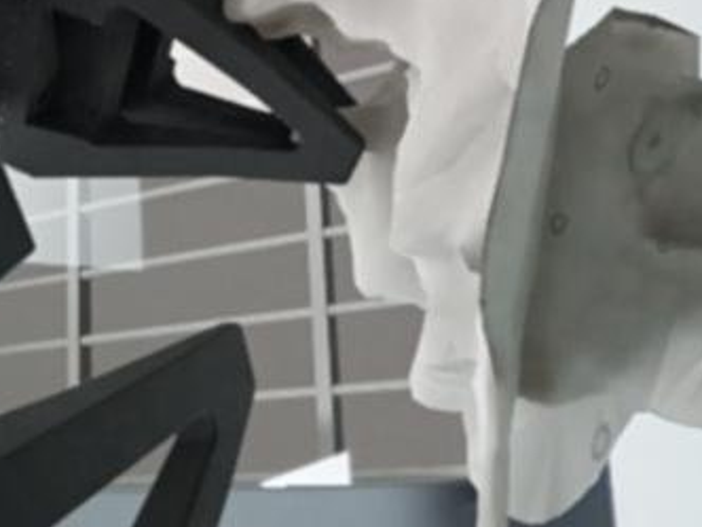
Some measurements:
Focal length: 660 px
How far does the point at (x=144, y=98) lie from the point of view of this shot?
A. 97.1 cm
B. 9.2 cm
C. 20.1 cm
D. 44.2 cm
C
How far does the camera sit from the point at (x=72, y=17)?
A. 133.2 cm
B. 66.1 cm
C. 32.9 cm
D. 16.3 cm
D
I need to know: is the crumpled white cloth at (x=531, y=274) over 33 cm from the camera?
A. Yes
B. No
B
